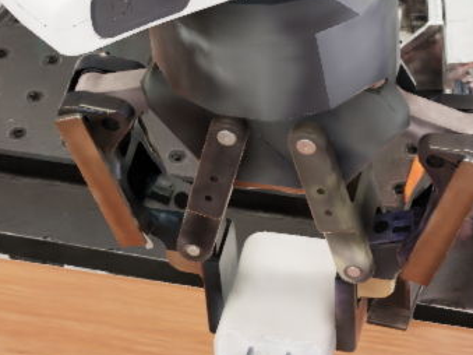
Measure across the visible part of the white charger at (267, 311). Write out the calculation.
True size ≈ 3.7 cm
Opposite edges: (224, 306), (334, 321)
Size in pixels = √((334 - 224)² + (321 - 306)²) = 111 px
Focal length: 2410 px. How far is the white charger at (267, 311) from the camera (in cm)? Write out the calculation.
Distance = focal length · true size / size in pixels = 2410 · 3.7 / 111 = 80.3 cm
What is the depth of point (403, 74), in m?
0.734
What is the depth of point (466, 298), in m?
1.026
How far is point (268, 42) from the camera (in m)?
0.687
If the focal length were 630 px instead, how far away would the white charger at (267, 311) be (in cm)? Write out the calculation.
Distance = focal length · true size / size in pixels = 630 · 3.7 / 111 = 21.0 cm
